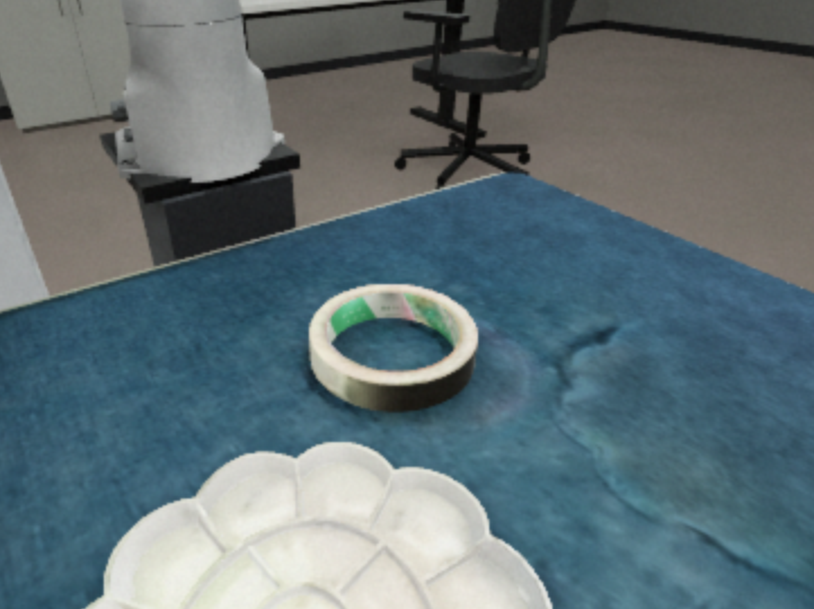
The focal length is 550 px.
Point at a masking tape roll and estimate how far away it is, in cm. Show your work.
Pixel: (416, 384)
Edge pixels: (311, 348), (477, 348)
Size in pixels = 477 - 311 = 166 px
Actual size: about 9.2 cm
Distance from the camera = focal length * actual size / size in pixels = 550 * 9.2 / 166 = 30.5 cm
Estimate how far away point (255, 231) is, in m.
0.605
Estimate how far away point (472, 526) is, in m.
0.232
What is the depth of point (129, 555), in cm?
22.3
